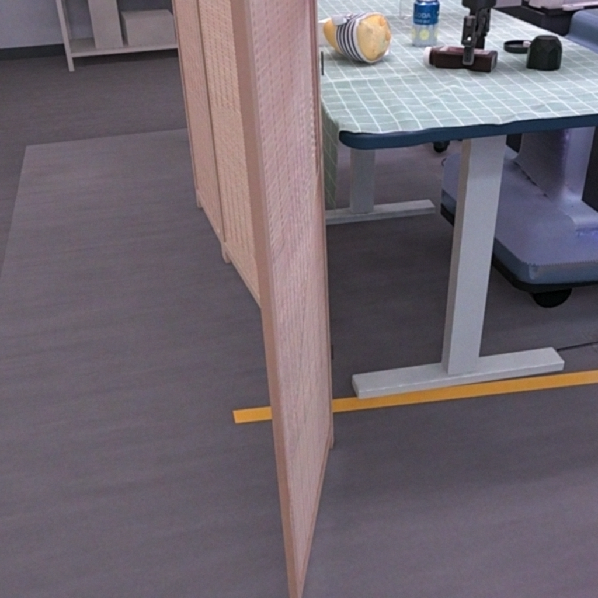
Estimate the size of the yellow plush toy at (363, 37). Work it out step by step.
True size ≈ 15.9 cm
Edge pixels: (325, 37), (391, 37)
Size in pixels = 391 - 325 = 66 px
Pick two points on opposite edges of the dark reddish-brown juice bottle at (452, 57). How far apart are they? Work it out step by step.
True size ≈ 15.2 cm
Edge pixels: (429, 55), (496, 62)
Size in pixels = sqrt((496 - 429)^2 + (62 - 55)^2) = 67 px
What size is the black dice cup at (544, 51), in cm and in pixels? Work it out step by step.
True size ≈ 8.5 cm
Edge pixels: (542, 71), (546, 35)
Size in pixels = sqrt((546 - 542)^2 + (71 - 35)^2) = 36 px
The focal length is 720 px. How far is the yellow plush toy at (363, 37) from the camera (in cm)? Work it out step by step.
Depth = focal length * true size / size in pixels = 720 * 15.9 / 66 = 173.5 cm
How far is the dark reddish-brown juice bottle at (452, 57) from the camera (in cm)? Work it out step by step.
Depth = focal length * true size / size in pixels = 720 * 15.2 / 67 = 163.3 cm
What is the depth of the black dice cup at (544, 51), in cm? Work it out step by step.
Depth = focal length * true size / size in pixels = 720 * 8.5 / 36 = 170.0 cm
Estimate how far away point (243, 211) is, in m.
2.08
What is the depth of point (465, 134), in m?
1.33
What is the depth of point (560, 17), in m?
2.17
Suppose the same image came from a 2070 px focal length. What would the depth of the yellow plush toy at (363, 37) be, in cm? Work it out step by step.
Depth = focal length * true size / size in pixels = 2070 * 15.9 / 66 = 498.7 cm
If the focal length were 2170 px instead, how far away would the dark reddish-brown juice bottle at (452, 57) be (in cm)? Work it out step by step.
Depth = focal length * true size / size in pixels = 2170 * 15.2 / 67 = 492.3 cm
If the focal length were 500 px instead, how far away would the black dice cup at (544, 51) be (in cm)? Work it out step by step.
Depth = focal length * true size / size in pixels = 500 * 8.5 / 36 = 118.1 cm
